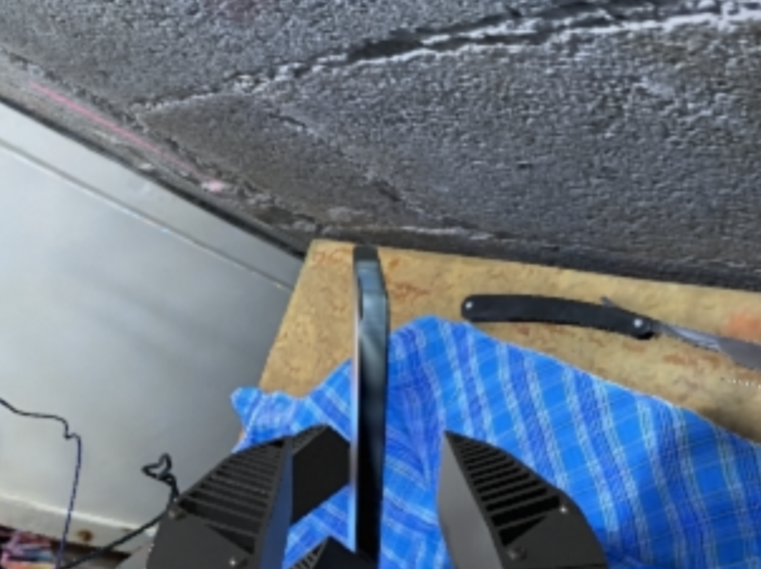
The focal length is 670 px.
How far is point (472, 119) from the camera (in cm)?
28.7
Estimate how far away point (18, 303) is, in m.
0.623
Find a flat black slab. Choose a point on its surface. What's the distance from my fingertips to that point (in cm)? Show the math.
Where the fingertips would meet: at (365, 471), depth ~ 18.1 cm
Flat black slab: at (369, 404), depth ~ 18.7 cm
Forward = object depth - fingertip depth = 18.7 - 18.1 = 0.6 cm
Right of the fingertips ~ 0.1 cm
Down from the fingertips ~ -1.8 cm
Straight-line distance = sqrt(forward**2 + right**2 + down**2) = sqrt(0.6**2 + 0.1**2 + (-1.8)**2) = 1.9 cm
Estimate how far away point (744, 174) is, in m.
0.229
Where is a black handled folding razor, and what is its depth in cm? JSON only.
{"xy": [558, 308], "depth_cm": 39.5}
